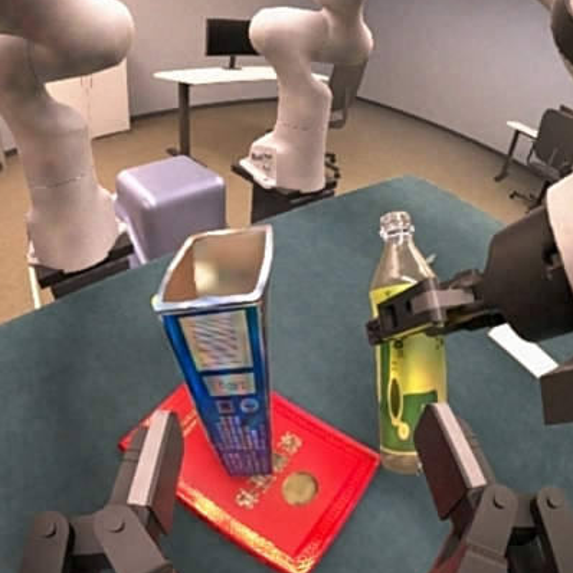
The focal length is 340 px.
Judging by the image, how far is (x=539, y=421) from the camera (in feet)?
1.19

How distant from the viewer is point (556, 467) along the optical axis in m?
0.31

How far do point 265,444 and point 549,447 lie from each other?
392 millimetres

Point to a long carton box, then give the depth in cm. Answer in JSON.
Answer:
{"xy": [232, 405], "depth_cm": 18.8}

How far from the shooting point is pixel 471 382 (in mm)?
408

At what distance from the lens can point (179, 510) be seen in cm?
25.8

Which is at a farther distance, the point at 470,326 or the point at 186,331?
the point at 470,326

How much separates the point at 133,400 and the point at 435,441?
13.00 inches

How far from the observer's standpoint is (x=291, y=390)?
0.38m

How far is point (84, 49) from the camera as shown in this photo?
11.07 inches

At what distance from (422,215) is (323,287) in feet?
1.29

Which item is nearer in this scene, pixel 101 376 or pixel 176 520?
pixel 176 520

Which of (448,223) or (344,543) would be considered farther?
(448,223)

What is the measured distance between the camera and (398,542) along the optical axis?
0.25m

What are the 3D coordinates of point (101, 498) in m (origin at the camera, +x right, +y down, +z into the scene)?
(-0.171, 0.203, 0.249)

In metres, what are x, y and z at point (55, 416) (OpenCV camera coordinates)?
(-0.252, 0.146, 0.300)

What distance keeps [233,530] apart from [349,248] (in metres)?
0.48

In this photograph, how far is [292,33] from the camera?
506 mm
